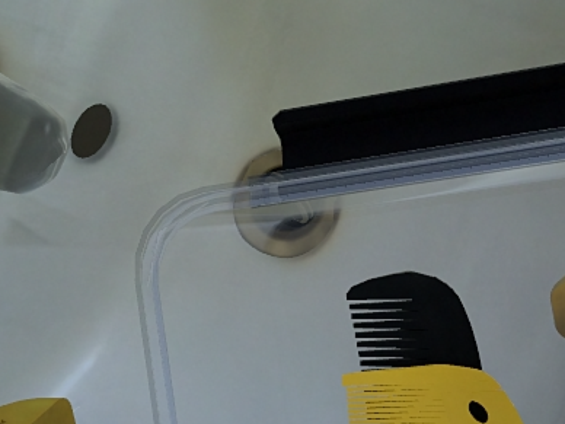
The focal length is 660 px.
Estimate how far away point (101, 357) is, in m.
0.405
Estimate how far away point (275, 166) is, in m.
0.424
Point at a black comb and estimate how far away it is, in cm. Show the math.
Pixel: (427, 313)
Endpoints: (413, 367), (415, 272)
Size in the image = sqrt((415 - 413)^2 + (367 - 272)^2) = 95 px
Actual size ≈ 2.8 cm
Depth = focal length * actual size / size in the image = 660 * 2.8 / 95 = 19.5 cm
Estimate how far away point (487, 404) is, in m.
0.189
